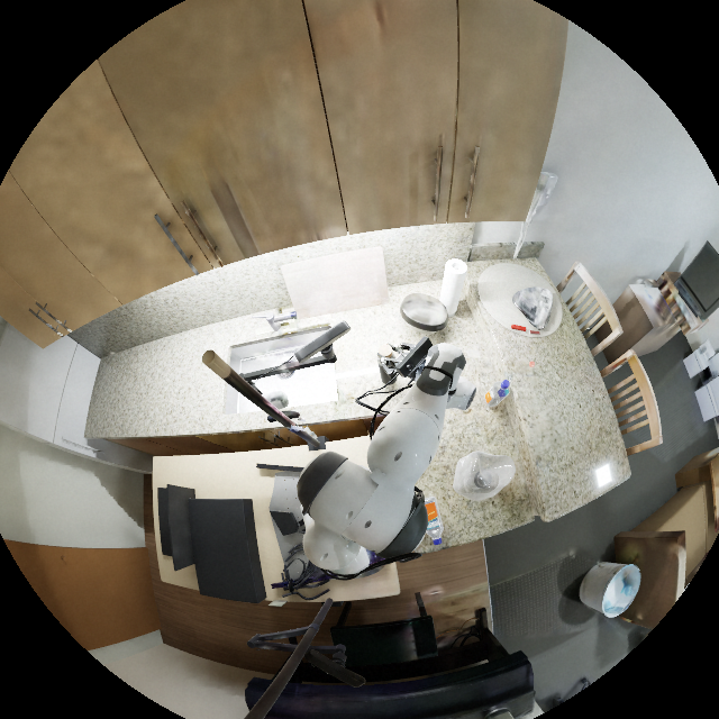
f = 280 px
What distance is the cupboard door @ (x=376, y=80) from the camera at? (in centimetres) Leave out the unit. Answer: 34.1
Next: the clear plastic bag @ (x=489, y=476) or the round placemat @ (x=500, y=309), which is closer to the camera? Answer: clear plastic bag
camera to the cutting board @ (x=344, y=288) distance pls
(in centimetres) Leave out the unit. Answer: 124.6
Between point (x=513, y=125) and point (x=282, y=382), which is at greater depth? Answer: point (x=282, y=382)
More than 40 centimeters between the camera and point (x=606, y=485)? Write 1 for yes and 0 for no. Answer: 1
